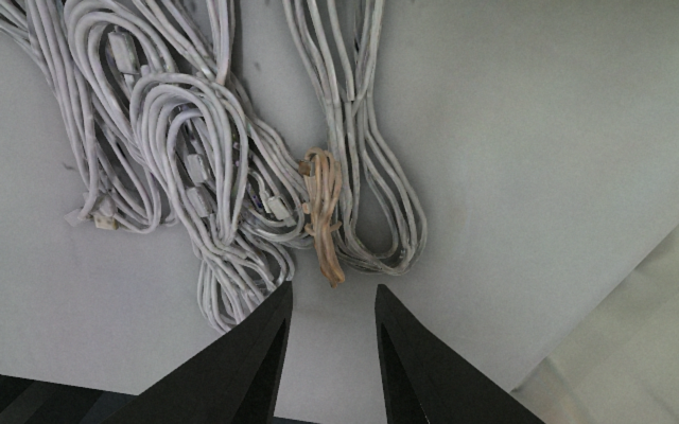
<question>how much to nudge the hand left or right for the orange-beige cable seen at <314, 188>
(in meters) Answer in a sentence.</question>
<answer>The left/right displacement of the orange-beige cable seen at <314, 188> relative to the tool tip is 0.012 m to the left.</answer>
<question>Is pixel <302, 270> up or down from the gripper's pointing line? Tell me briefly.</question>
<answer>It's down in the gripper's frame.</answer>
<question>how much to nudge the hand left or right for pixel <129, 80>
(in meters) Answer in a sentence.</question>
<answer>The left/right displacement of pixel <129, 80> relative to the tool tip is 0.104 m to the left.</answer>
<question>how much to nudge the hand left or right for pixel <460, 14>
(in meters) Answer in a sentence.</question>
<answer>The left/right displacement of pixel <460, 14> relative to the tool tip is 0.062 m to the right.</answer>
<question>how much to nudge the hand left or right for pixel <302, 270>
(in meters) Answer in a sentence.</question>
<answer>The left/right displacement of pixel <302, 270> relative to the tool tip is 0.026 m to the left.</answer>
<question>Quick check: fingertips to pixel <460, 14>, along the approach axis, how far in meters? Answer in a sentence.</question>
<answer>Depth-wise, along the approach, pixel <460, 14> lies in front of the fingers by 0.071 m.</answer>
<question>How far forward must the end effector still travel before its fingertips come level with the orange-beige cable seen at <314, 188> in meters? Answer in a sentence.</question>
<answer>The remaining forward travel before the fingers are even with the orange-beige cable seen at <314, 188> is 0.052 m.</answer>
